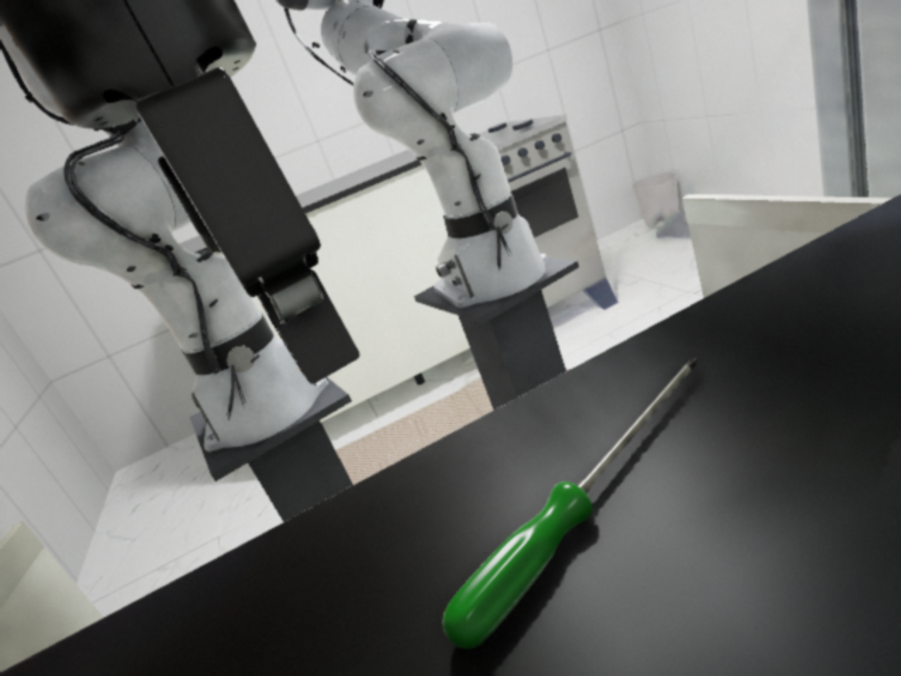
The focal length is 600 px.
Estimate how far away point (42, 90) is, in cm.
62.2
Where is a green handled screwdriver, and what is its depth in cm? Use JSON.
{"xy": [520, 564], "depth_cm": 29.0}
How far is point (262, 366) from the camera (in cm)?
77.4
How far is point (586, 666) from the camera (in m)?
0.254
